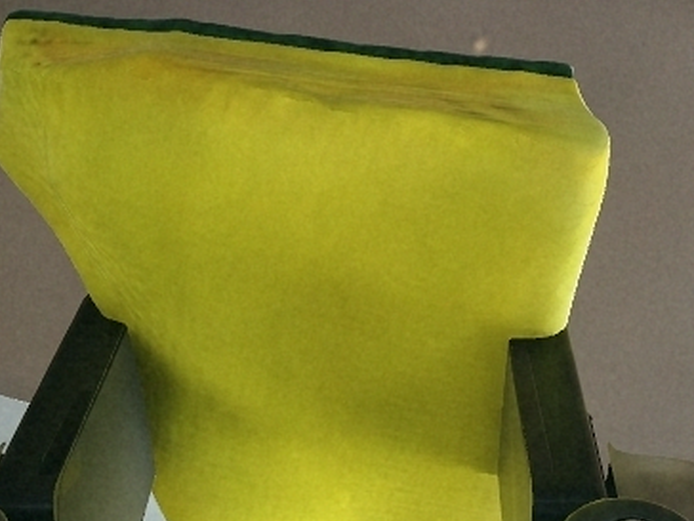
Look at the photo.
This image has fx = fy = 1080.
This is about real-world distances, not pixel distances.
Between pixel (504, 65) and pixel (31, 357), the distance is 29.8 cm.
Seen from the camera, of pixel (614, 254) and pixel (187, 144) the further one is pixel (614, 254).
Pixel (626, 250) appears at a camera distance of 33.1 cm.
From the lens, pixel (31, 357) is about 37.6 cm away.
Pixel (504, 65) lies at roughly 11.0 cm from the camera.
